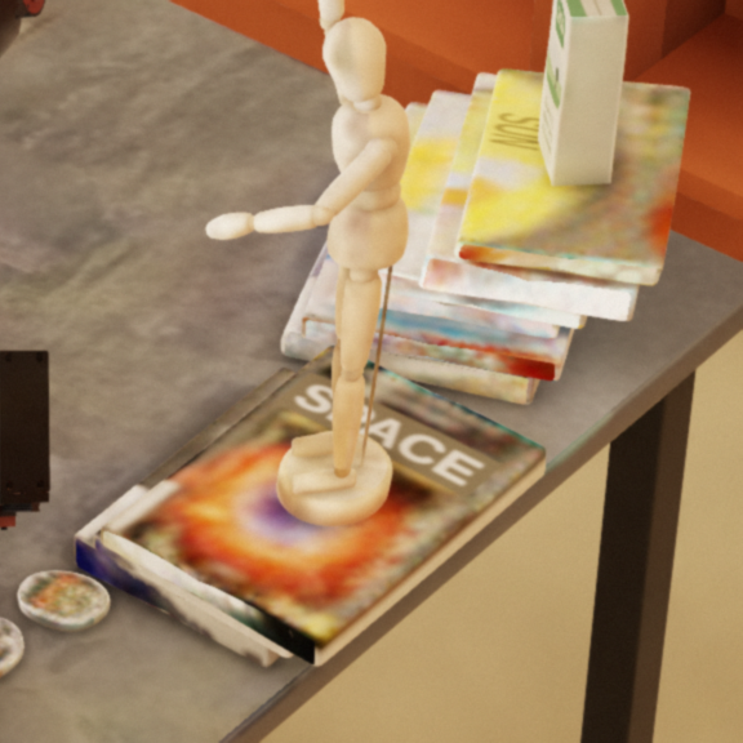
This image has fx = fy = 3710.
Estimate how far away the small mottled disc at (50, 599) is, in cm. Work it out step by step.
Real span ≈ 5.5 cm
Edges: (18, 596), (109, 605)
Apparent span = sqrt((109 - 18)^2 + (605 - 596)^2) = 91 px
Distance = focal length * real span / apparent span = 3710 * 5.5 / 91 = 224.2 cm
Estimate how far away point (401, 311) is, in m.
2.38
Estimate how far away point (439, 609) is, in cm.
333.2
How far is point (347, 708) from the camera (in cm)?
323.3
